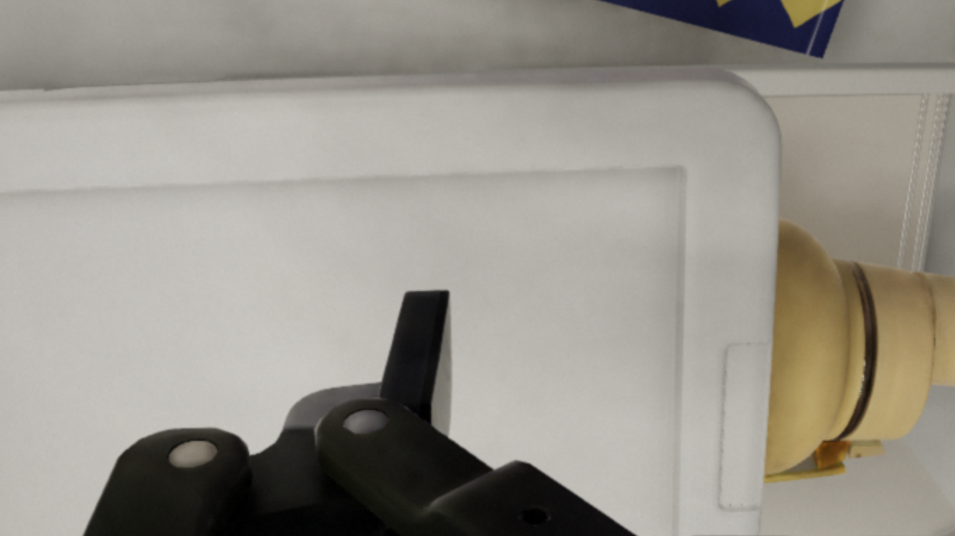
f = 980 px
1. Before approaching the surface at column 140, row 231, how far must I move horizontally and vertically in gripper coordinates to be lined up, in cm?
Left 13 centimetres; down 2 centimetres.
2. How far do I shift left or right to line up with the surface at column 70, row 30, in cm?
Left 19 centimetres.
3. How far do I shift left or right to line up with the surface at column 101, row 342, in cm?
Left 15 centimetres.
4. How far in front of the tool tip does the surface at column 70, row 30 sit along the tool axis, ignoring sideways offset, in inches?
8 inches.
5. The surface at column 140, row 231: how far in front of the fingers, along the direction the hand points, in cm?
9 centimetres.
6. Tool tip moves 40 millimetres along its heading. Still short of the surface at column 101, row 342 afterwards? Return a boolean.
True
